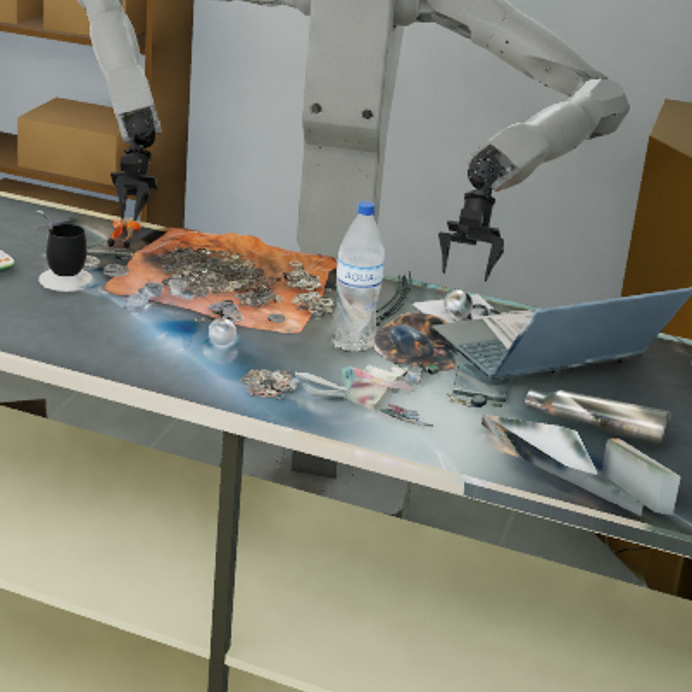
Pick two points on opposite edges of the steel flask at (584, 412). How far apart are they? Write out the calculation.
Physical size ≈ 24.1 cm
Endpoints: (522, 400), (667, 429)
Size in the image = √((667 - 522)² + (429 - 400)²) = 148 px
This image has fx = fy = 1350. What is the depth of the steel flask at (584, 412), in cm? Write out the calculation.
Depth = focal length · physical size / size in the image = 1350 · 24.1 / 148 = 219.8 cm
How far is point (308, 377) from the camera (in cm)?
235.0
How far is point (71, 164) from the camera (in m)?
4.558
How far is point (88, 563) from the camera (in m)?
2.705
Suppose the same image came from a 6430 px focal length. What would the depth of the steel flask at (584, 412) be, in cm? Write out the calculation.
Depth = focal length · physical size / size in the image = 6430 · 24.1 / 148 = 1047.0 cm
